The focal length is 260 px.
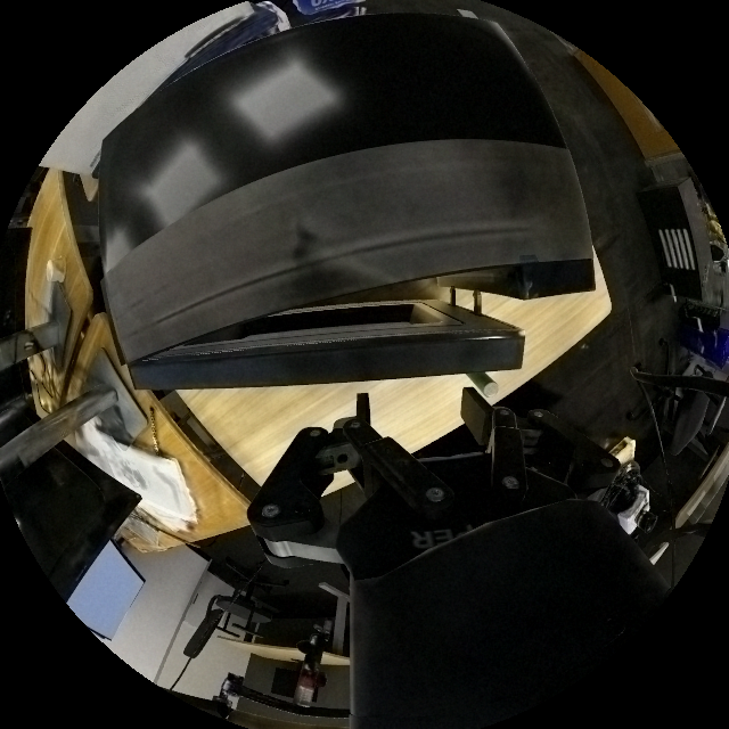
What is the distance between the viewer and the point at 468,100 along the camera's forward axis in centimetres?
11.1

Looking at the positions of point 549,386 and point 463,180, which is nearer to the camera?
point 463,180

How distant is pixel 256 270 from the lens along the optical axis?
6.16 inches

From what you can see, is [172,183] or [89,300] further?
[89,300]

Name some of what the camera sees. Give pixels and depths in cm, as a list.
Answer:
- black microwave (344, 148): 13.0 cm

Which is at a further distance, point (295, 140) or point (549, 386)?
point (549, 386)

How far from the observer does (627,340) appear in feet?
3.450

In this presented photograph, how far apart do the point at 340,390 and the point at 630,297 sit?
1786 mm

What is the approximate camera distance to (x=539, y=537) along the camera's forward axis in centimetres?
3.0

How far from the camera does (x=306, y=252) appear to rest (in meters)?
0.153

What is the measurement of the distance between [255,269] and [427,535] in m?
0.171

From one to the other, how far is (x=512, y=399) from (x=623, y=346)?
2.998ft

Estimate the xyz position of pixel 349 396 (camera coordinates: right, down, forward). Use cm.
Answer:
(-2.8, 5.8, 46.8)

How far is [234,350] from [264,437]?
0.382 m

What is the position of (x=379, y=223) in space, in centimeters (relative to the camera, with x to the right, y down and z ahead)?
(0.9, -8.7, 14.7)

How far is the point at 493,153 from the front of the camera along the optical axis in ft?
0.410

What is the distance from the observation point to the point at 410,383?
18.01 inches

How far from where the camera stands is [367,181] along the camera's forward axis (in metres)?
0.137
